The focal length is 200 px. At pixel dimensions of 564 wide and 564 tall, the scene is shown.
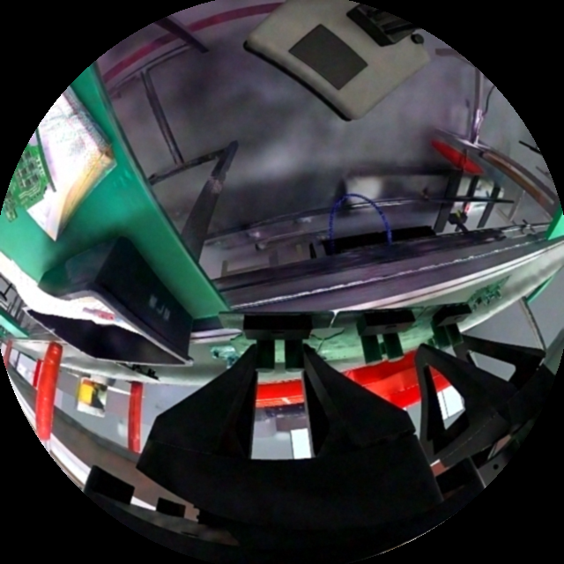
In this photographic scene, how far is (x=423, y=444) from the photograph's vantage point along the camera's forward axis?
64mm

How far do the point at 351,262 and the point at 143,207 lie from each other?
0.291m

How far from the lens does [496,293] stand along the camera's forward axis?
12.34 inches

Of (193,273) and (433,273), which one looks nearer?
(193,273)

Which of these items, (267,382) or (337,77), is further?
(267,382)

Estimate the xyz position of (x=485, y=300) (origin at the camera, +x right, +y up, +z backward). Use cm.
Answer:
(51.1, -4.5, -31.4)

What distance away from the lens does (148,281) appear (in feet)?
0.564

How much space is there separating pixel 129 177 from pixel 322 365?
0.176m

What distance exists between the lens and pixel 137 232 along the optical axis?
0.475 ft

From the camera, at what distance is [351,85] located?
0.372 metres

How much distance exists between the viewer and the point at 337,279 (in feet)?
0.931

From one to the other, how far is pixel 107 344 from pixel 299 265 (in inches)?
14.80

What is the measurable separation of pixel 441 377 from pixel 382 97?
1081 mm

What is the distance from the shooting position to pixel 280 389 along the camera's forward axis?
636 mm

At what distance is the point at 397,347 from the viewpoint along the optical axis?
0.322ft

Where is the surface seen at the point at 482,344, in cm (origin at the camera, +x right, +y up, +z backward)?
(14.1, -4.4, -8.5)

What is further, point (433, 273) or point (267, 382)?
point (267, 382)

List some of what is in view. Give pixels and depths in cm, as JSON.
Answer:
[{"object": "black plastic tray", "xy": [113, 273], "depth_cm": 12.2}, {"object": "red post", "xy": [135, 425], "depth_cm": 55.5}]
